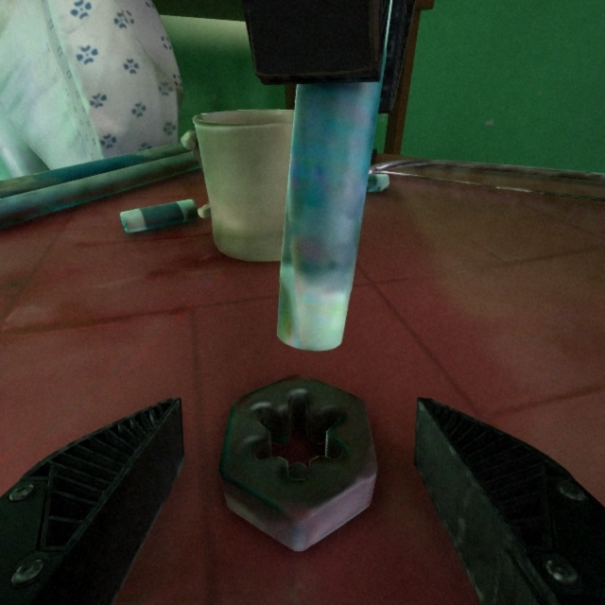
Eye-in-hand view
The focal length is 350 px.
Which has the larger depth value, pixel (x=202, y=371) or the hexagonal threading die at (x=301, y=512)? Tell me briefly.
Probably pixel (x=202, y=371).
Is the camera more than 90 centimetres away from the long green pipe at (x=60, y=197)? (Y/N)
N
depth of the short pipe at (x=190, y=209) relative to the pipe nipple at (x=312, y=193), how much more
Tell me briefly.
Something like 26.7 centimetres.
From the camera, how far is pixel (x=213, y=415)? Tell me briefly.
Estimated at 16.2 centimetres.
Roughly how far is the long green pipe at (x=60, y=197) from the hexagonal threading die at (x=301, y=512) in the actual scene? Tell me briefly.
41.5 centimetres
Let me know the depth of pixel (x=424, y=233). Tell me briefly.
Roughly 33.6 centimetres from the viewpoint.
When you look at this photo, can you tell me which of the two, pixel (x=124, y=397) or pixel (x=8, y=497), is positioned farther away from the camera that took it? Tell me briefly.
Probably pixel (x=124, y=397).
